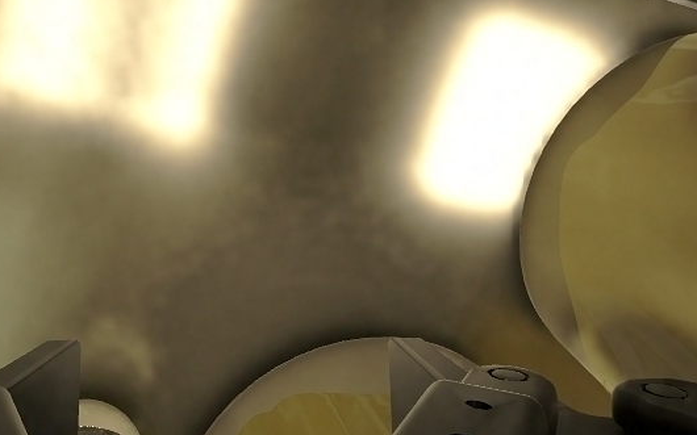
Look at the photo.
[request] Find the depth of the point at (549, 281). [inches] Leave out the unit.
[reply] 10.2
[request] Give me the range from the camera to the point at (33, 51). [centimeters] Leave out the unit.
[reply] 18.6
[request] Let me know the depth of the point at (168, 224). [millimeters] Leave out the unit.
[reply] 226
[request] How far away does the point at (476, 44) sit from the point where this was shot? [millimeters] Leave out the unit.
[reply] 242
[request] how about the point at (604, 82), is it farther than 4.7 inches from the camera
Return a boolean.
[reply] true
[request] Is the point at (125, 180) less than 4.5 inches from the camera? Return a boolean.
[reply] false
